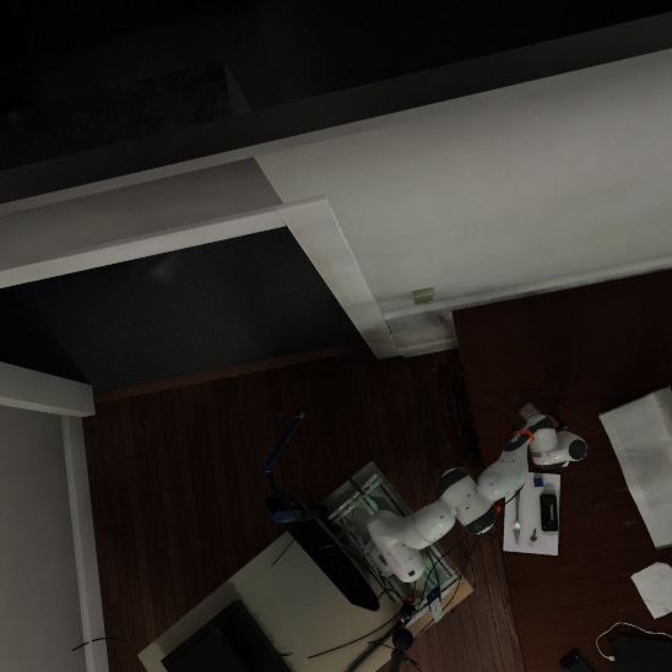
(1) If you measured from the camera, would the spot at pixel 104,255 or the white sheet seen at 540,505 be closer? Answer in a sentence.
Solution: Between the spot at pixel 104,255 and the white sheet seen at 540,505, the one closer to the camera is the spot at pixel 104,255.
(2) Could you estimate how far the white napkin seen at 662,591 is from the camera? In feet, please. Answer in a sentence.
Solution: The camera is separated from the white napkin seen at 662,591 by 9.2 feet.
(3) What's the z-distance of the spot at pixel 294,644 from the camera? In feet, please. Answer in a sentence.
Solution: The spot at pixel 294,644 is at a depth of 9.7 feet.
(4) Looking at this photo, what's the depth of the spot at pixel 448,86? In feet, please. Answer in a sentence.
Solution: The spot at pixel 448,86 is at a depth of 4.2 feet.
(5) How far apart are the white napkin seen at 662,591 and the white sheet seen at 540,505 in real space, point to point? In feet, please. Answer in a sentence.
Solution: The white napkin seen at 662,591 and the white sheet seen at 540,505 are 1.7 feet apart.
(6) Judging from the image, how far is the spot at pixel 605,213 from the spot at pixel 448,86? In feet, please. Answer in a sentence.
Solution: The estimated distance from the spot at pixel 448,86 to the spot at pixel 605,213 is 3.6 feet.
